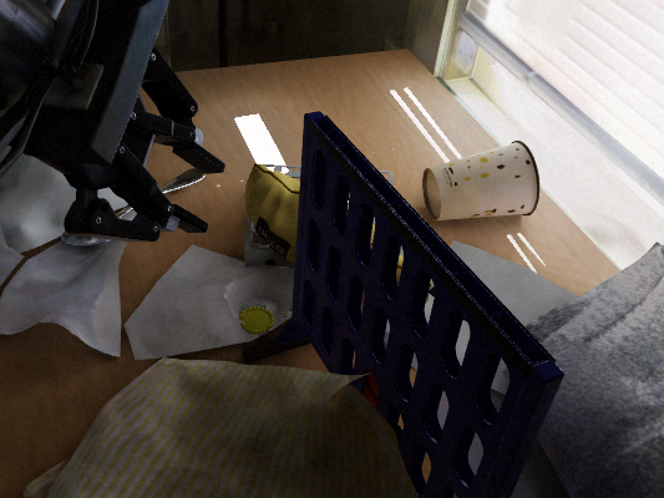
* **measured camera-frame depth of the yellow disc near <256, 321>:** 67 cm
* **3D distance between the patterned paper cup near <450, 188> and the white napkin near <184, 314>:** 31 cm
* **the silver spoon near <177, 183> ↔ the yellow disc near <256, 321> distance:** 23 cm
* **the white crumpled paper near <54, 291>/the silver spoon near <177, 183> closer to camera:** the white crumpled paper
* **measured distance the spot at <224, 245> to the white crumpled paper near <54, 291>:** 18 cm
